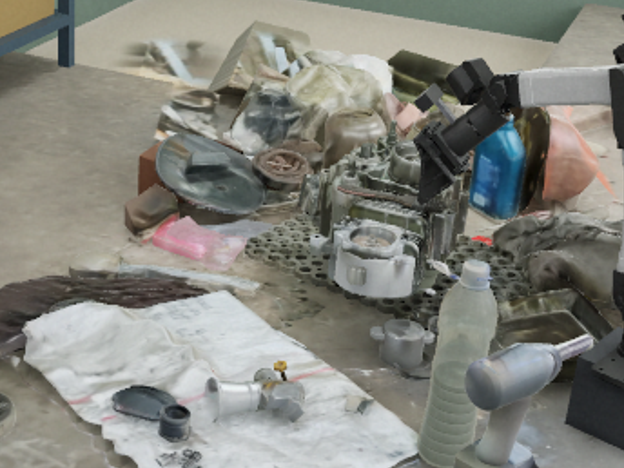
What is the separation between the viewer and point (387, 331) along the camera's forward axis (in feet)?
7.10

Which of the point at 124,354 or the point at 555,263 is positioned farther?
the point at 555,263

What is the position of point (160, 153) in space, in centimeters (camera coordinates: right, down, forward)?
(-31.7, -16.9, 264.5)

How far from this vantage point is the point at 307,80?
2.96 m

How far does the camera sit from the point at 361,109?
2862 millimetres

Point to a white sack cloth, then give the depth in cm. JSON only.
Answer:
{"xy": [321, 439], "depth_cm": 193.4}

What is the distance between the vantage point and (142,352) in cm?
209.9

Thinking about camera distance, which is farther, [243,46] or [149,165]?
[243,46]

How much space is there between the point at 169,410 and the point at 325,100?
44.90 inches

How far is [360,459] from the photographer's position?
189.2 cm

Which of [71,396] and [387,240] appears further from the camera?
[387,240]

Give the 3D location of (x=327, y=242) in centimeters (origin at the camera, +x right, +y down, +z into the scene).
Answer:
(2.6, 1.4, 218.4)

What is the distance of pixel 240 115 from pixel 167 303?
2.589 feet

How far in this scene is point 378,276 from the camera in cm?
211.5

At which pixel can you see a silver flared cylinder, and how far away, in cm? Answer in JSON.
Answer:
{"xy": [247, 401], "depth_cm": 196.5}

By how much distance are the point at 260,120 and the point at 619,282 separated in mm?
1185

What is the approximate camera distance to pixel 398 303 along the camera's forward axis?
2349mm

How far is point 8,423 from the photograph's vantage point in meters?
1.90

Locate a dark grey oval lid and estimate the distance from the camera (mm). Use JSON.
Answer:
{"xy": [151, 403], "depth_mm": 1955}

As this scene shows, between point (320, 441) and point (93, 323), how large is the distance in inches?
18.85
